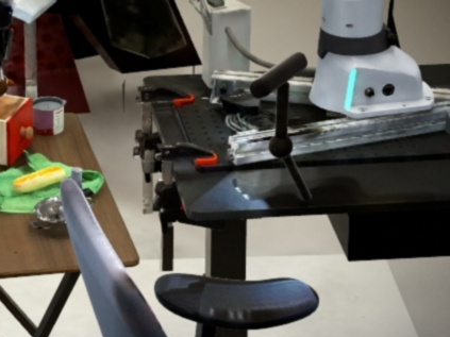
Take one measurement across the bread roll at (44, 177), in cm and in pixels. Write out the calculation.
True size ≈ 10.0 cm
Edges: (13, 188), (64, 171)
Size in the image = √((64 − 13)² + (188 − 171)²) = 54 px
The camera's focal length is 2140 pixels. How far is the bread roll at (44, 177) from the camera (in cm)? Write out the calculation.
Distance = focal length × true size ÷ size in the image = 2140 × 10.0 ÷ 54 = 396.3 cm
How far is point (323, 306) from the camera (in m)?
4.941
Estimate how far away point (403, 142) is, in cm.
384.4
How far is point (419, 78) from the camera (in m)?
3.847
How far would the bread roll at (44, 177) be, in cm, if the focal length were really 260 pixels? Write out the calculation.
Distance = focal length × true size ÷ size in the image = 260 × 10.0 ÷ 54 = 48.1 cm
